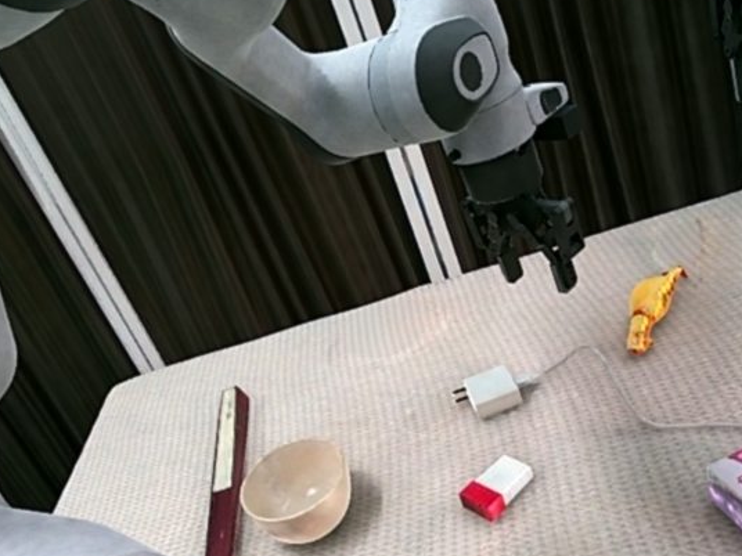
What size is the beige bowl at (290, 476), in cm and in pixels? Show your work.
Physical size ≈ 10.9 cm
Edge pixels: (249, 517), (347, 468)
Apparent size = √((347 − 249)² + (517 − 468)²) = 110 px
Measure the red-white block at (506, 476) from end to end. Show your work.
Physical size ≈ 3.6 cm
Edge pixels: (494, 464), (520, 490)
Apparent size = √((520 − 494)² + (490 − 464)²) = 37 px
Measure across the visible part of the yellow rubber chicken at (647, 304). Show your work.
Physical size ≈ 4.2 cm
Edge pixels: (629, 296), (664, 313)
Apparent size = √((664 − 629)² + (313 − 296)²) = 39 px
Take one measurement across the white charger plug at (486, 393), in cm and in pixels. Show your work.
Physical size ≈ 5.0 cm
Edge pixels: (479, 374), (494, 413)
Apparent size = √((494 − 479)² + (413 − 374)²) = 42 px
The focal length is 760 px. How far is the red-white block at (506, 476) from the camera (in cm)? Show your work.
Depth = focal length × physical size / apparent size = 760 × 3.6 / 37 = 73.9 cm
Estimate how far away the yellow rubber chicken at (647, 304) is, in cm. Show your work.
Depth = focal length × physical size / apparent size = 760 × 4.2 / 39 = 81.8 cm
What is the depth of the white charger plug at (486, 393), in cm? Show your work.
Depth = focal length × physical size / apparent size = 760 × 5.0 / 42 = 90.5 cm
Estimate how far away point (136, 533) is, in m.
0.91
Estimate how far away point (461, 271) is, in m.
1.38
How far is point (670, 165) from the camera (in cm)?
137.7
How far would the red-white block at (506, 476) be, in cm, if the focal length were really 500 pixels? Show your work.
Depth = focal length × physical size / apparent size = 500 × 3.6 / 37 = 48.6 cm
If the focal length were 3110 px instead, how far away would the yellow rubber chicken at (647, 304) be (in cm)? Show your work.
Depth = focal length × physical size / apparent size = 3110 × 4.2 / 39 = 334.9 cm
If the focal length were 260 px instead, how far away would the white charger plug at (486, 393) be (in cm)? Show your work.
Depth = focal length × physical size / apparent size = 260 × 5.0 / 42 = 31.0 cm
